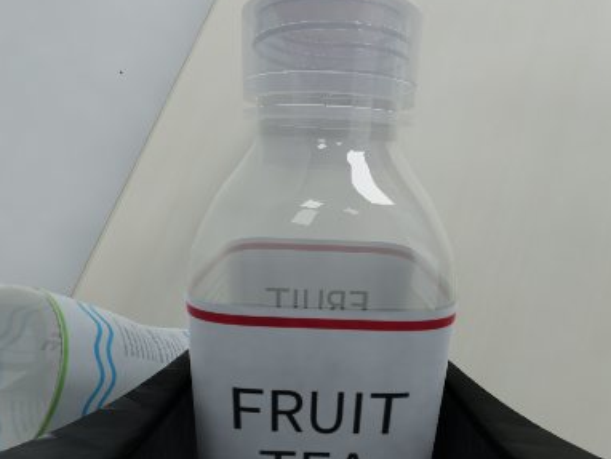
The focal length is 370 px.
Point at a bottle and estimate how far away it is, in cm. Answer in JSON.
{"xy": [343, 306], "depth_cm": 7.1}
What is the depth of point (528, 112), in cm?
23.8
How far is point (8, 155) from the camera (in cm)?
27.3
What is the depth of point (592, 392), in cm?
18.8
